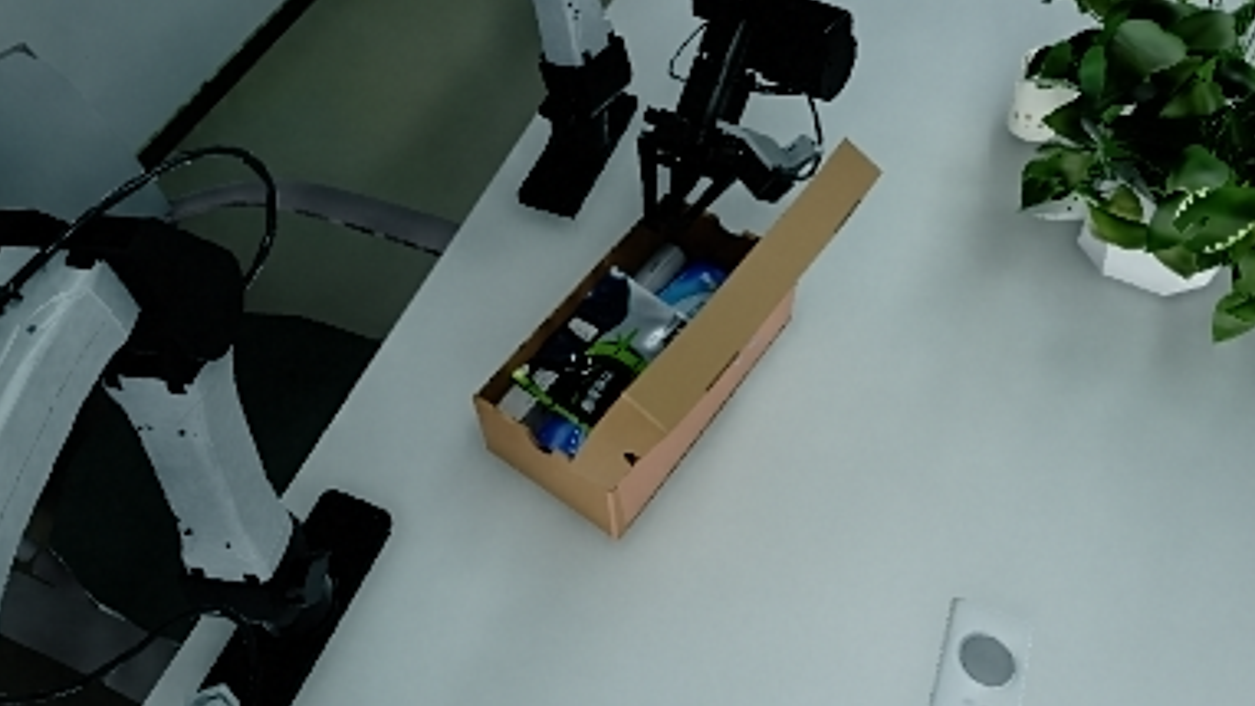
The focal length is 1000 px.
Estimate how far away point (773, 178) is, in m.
0.81
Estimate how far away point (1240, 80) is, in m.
0.80
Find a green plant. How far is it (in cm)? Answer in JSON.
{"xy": [1197, 182], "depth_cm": 77.0}
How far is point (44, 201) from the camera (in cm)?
123.1
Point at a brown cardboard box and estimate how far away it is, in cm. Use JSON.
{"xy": [675, 385], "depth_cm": 67.1}
